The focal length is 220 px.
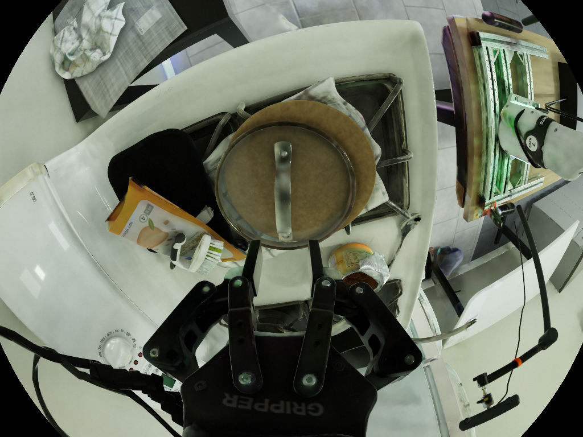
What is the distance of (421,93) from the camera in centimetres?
22.5

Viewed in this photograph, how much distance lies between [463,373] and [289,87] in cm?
202.7

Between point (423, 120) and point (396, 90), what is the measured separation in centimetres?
8.2

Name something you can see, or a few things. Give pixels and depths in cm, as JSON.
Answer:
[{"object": "stove grate", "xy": [398, 83], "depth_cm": 19.5}, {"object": "glass lid", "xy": [259, 180], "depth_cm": 22.9}, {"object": "white checked cloth", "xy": [102, 58], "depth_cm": 26.0}, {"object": "oven knob", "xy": [122, 351], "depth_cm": 21.3}]

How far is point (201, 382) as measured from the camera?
7.0 centimetres

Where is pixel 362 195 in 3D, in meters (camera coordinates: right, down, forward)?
(0.087, -0.028, 0.258)

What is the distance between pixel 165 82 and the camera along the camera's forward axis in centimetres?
20.9

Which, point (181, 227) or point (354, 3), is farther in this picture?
point (354, 3)

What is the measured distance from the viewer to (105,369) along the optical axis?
0.204 feet

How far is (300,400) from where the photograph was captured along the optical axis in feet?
0.22

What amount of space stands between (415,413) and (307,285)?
0.51 metres

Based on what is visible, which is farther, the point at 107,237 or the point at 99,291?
the point at 107,237

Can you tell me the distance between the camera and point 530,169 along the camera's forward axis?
431 millimetres

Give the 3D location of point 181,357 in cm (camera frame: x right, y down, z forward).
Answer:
(-5.0, 6.4, 7.7)

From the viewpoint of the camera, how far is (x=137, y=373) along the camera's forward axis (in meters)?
0.07

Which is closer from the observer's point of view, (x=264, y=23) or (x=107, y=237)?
(x=107, y=237)

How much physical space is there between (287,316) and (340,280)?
45.1cm

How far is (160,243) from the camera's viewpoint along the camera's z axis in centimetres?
27.0
